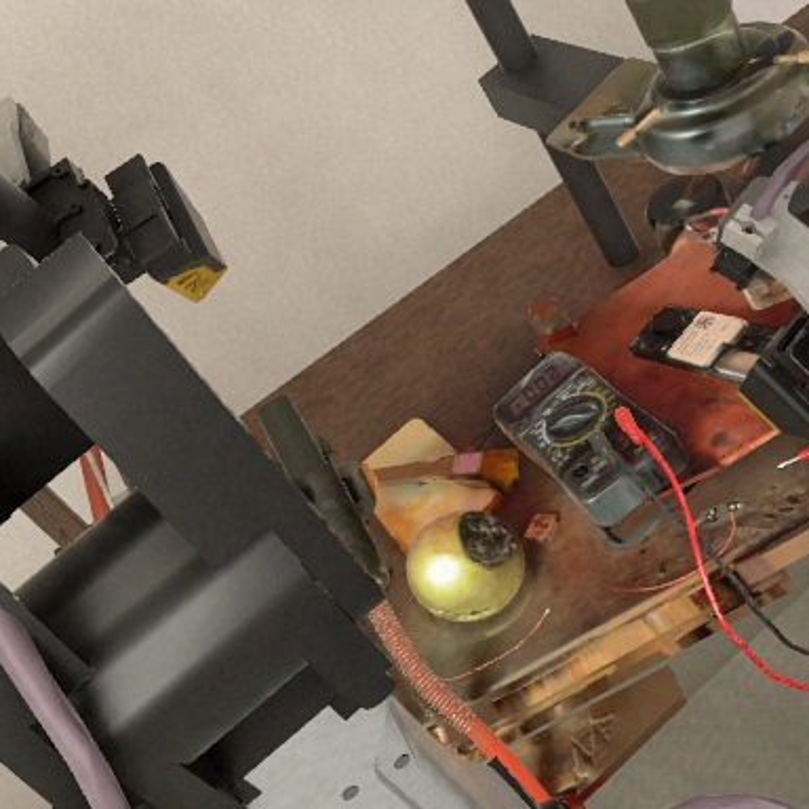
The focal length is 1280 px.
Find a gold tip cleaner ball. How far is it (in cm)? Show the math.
Location: (456, 555)
Edge pixels: (406, 565), (524, 565)
Span in pixels = 524 − 406 = 118 px
True span ≈ 7.2 cm
Distance = focal length × true span ÷ span in pixels = 1280 × 7.2 ÷ 118 = 78.1 cm
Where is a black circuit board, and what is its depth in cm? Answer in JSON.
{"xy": [708, 331], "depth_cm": 80.9}
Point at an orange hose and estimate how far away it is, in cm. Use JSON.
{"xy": [515, 765], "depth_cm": 72.8}
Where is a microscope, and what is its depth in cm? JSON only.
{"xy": [713, 119], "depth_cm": 67.1}
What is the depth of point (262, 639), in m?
0.298
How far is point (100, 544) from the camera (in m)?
0.307
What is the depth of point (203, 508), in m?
0.282
